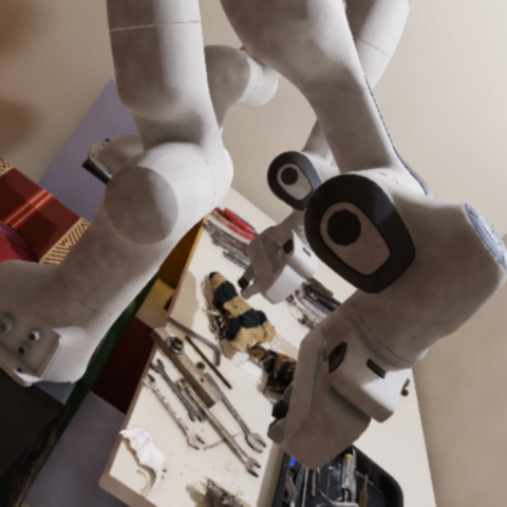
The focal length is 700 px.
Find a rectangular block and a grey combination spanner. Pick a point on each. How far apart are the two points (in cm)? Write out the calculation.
Rectangular block: pixel (195, 375), depth: about 120.8 cm
Grey combination spanner: pixel (250, 435), depth: about 120.4 cm
Difference across the image: about 14.0 cm
Depth difference = 120.8 - 120.4 = 0.4 cm
Total distance = sqrt(difference across the image^2 + depth difference^2) = sqrt(14.0^2 + 0.4^2) = 14.0 cm
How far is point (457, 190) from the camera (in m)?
1.922
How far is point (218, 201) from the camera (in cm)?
91.5
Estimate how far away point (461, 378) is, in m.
1.696
